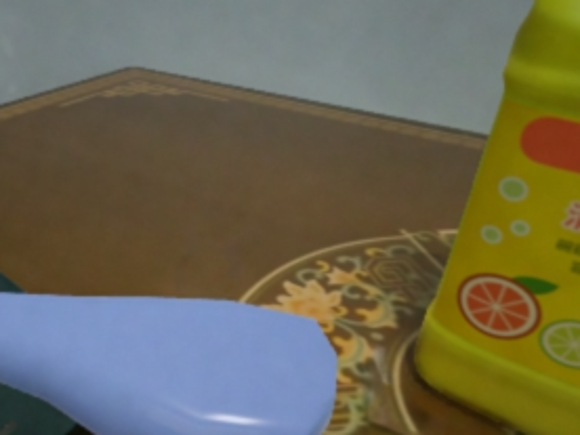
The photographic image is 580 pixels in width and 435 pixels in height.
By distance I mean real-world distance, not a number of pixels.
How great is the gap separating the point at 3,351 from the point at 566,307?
0.26 meters

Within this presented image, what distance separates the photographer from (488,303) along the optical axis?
11.15 inches

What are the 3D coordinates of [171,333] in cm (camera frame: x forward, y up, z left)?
(4.7, -1.0, 1.0)

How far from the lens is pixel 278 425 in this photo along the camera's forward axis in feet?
0.14

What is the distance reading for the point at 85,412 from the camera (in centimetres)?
4.3

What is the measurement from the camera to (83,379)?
43 millimetres

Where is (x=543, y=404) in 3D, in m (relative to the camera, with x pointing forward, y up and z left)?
(0.285, -0.085, -0.107)

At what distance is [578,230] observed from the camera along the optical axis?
25.6cm

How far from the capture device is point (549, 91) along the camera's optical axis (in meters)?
0.24

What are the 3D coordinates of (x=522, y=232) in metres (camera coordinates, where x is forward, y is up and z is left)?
(0.266, -0.008, -0.089)

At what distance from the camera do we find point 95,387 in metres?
0.04

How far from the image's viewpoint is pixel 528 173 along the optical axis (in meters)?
0.26

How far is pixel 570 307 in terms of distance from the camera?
267 millimetres
